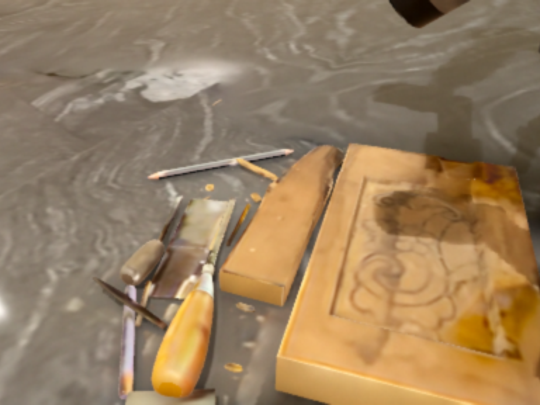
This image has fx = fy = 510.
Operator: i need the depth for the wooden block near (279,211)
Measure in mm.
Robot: 484 mm
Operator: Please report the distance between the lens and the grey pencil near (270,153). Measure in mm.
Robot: 607 mm
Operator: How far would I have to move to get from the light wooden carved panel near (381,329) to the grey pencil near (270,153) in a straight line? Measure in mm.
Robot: 303 mm
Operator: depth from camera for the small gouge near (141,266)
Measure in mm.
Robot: 418 mm
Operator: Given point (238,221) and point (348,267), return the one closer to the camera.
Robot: Point (348,267)
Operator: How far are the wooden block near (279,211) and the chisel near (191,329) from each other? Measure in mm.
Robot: 168 mm
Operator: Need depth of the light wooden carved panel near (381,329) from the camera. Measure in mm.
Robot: 350 mm
